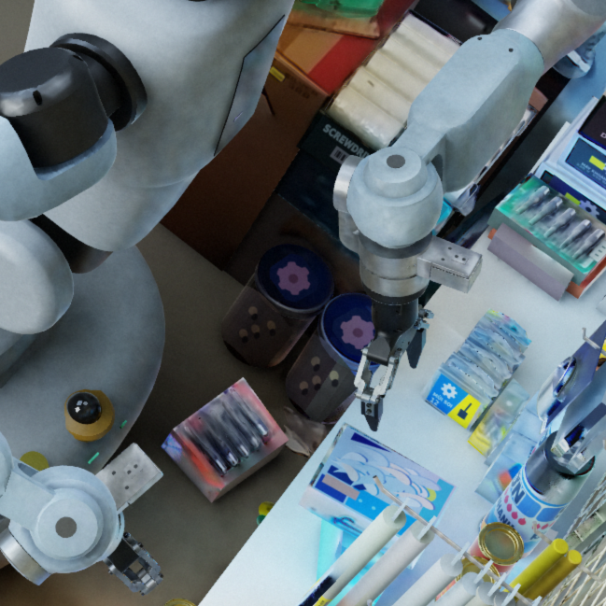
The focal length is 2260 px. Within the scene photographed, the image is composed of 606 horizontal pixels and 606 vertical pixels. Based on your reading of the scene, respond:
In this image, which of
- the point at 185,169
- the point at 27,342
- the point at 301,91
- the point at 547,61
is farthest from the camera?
the point at 301,91

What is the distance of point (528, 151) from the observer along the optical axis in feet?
10.323

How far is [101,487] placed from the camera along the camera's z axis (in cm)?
200.3

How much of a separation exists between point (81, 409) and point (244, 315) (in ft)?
1.459

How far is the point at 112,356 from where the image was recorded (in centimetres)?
273.5

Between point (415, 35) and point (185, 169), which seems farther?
point (415, 35)

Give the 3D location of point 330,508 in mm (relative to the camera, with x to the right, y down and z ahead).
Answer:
(29, 223, 2455)

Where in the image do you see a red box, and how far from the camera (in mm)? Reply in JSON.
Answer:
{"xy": [206, 443], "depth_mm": 2973}

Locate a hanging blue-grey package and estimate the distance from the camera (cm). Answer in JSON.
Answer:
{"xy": [605, 381], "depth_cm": 226.7}

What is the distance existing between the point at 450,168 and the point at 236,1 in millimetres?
321

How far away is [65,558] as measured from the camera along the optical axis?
6.499ft

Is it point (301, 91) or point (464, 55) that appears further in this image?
point (301, 91)

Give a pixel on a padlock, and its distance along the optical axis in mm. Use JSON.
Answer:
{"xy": [567, 377], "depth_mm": 2283}

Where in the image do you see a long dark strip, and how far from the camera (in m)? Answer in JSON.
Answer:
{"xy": [596, 524], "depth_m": 2.281}

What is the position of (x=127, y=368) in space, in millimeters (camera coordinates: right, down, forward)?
(-213, 79, 2740)

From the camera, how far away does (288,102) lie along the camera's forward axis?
289.9cm

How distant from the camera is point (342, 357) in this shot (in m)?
2.980

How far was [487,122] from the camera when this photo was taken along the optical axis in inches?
90.33

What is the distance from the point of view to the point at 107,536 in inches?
78.71

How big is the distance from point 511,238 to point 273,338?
382 mm

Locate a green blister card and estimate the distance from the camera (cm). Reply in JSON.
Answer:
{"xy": [530, 209], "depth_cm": 288.3}

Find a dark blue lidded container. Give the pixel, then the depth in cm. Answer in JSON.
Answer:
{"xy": [260, 343], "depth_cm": 306.7}

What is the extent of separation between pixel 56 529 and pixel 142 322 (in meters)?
0.833
